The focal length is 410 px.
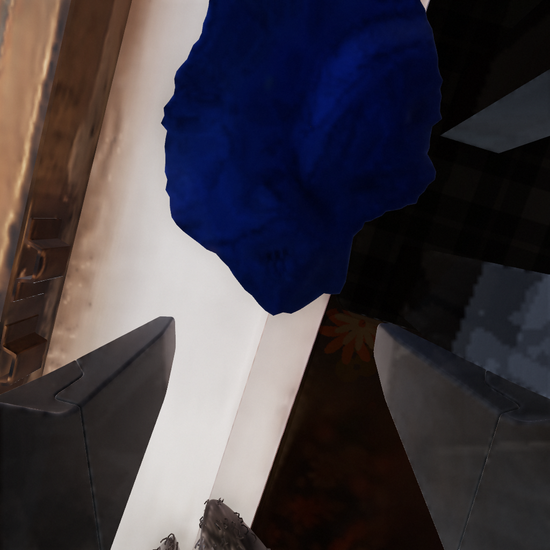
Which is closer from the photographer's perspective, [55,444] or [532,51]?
[55,444]

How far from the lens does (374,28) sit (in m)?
0.131

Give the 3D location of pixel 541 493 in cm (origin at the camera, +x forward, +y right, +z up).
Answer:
(5.9, 3.8, -3.1)

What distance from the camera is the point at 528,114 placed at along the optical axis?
26.94 inches

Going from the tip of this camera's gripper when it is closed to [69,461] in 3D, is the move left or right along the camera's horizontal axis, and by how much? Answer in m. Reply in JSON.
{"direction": "left", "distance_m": 0.031}

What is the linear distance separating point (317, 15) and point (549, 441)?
132 millimetres

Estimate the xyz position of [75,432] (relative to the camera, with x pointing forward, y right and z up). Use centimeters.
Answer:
(6.2, -3.0, -2.4)

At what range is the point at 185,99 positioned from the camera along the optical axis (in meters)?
0.145

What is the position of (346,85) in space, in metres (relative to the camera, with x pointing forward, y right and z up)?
(0.126, 0.022, 0.059)

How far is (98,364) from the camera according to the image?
0.078 metres

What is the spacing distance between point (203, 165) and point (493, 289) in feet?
1.540

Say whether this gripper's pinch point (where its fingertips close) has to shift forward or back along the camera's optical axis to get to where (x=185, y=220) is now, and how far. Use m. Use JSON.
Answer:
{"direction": "forward", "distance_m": 0.030}

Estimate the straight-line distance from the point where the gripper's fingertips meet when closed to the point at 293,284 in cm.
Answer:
2.8

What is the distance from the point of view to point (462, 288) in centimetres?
58.6

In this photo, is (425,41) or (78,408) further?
(425,41)

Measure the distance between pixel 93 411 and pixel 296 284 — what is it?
8.5 cm

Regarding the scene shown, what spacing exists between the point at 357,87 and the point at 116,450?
0.380 feet

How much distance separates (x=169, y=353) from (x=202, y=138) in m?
0.077

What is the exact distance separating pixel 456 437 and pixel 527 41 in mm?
754

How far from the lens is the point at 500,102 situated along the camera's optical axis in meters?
0.672

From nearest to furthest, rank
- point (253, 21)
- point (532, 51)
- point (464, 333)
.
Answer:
point (253, 21)
point (464, 333)
point (532, 51)

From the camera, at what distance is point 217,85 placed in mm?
135

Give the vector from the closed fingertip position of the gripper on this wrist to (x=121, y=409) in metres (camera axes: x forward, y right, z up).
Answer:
(-0.039, -0.030, -0.008)

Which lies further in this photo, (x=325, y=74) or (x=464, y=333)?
(x=464, y=333)

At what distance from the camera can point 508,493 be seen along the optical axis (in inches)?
2.56

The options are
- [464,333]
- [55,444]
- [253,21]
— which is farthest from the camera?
[464,333]

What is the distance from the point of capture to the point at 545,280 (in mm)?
409
